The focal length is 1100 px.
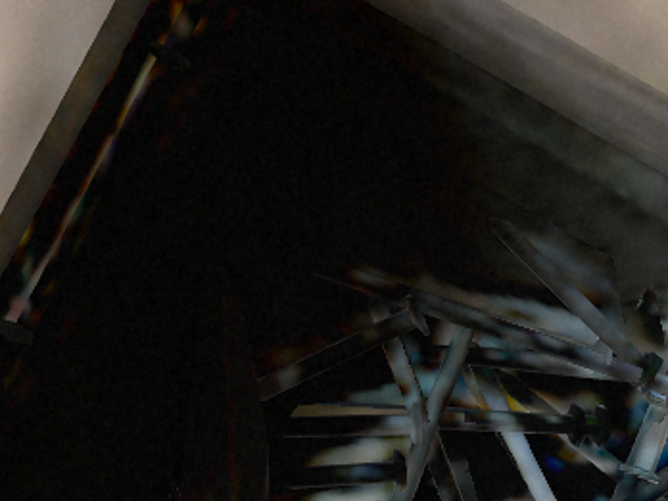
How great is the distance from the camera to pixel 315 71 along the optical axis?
92 mm

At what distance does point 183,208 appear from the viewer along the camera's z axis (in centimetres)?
9.5

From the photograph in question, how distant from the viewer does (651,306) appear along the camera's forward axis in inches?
4.33

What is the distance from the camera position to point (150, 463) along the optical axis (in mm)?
98

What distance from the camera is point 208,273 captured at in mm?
98

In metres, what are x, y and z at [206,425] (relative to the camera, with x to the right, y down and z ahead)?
(-0.011, 0.015, 0.092)

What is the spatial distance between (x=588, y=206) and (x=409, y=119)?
2.1 centimetres

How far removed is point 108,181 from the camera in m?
0.09

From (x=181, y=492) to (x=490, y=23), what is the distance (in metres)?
0.05

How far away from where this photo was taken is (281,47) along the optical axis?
91mm

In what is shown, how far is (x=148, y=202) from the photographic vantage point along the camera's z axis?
95 millimetres

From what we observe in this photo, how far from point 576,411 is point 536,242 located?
1.7 centimetres

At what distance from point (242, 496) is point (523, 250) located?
1.35 inches

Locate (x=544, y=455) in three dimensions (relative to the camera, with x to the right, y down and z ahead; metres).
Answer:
(0.021, 0.020, 0.112)

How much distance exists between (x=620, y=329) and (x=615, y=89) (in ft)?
0.15

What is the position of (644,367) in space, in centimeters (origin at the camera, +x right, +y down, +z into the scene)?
(2.9, 1.1, 10.6)

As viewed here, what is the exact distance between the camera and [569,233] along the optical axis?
0.343 ft

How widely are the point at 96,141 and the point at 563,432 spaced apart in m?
0.05
